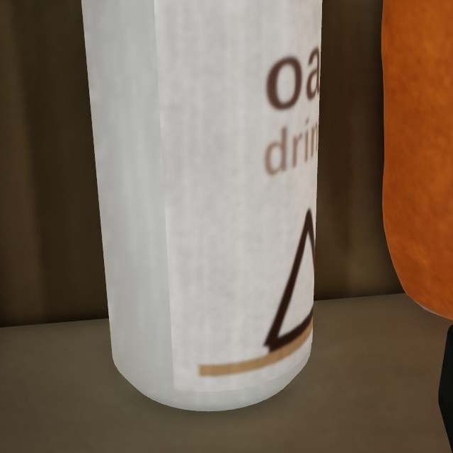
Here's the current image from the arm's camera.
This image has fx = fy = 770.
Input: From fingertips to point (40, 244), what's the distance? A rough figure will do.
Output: About 6 in.
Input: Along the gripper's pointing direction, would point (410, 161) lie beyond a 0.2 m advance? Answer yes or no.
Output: No.
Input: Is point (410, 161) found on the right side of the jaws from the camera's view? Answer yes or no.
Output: Yes.
